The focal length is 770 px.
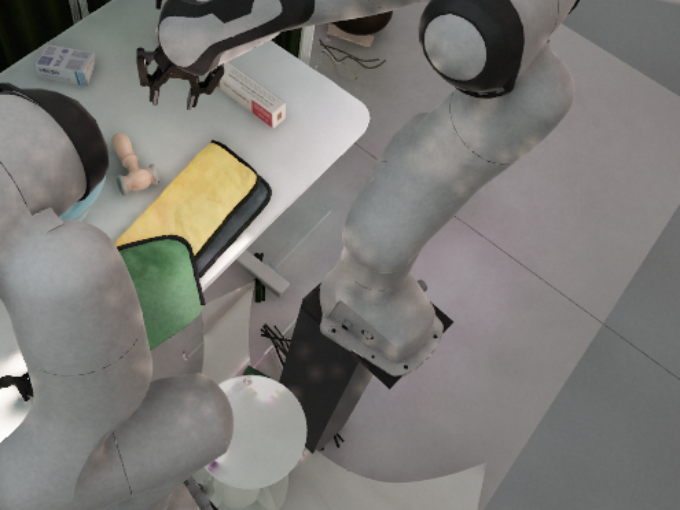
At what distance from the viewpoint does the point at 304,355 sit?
4.868 feet

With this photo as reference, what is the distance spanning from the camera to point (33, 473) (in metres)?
0.739

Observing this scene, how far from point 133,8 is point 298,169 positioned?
51.3cm

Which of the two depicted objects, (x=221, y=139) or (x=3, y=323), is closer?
(x=3, y=323)

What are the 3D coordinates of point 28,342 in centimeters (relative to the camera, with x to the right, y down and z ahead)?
(-25.9, 7.3, 63.4)

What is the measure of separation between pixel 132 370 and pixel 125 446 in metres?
0.127

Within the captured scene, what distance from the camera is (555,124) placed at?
0.827 meters

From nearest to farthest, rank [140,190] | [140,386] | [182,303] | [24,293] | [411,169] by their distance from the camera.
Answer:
[24,293]
[140,386]
[411,169]
[182,303]
[140,190]

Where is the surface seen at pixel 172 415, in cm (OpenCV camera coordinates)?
(-17.3, 16.6, 79.6)

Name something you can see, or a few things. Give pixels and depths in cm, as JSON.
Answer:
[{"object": "long white box", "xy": [230, 83], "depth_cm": 147.5}, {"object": "mallet", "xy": [142, 178], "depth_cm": 135.2}]

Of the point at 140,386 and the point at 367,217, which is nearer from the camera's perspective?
the point at 140,386

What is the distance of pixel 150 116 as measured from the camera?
4.804ft

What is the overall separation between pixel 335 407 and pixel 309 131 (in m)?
0.547

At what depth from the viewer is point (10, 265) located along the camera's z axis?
23.78 inches

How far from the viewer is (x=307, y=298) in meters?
1.331

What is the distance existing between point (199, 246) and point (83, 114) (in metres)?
0.669

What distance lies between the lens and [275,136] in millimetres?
1490

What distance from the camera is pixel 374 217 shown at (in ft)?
3.173
